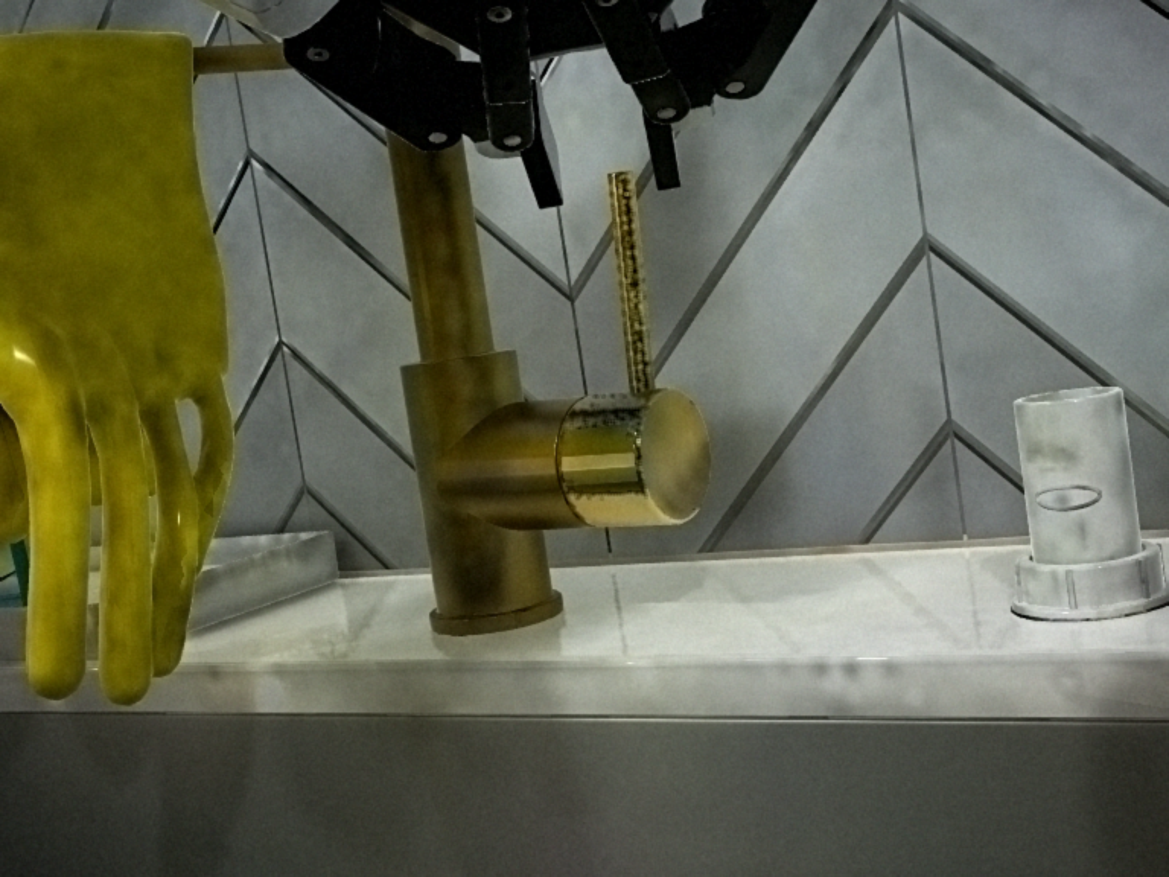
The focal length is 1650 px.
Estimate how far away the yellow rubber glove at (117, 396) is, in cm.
49.2
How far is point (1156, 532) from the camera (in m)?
0.55
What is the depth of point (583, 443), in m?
0.52
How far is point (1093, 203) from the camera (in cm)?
54.4
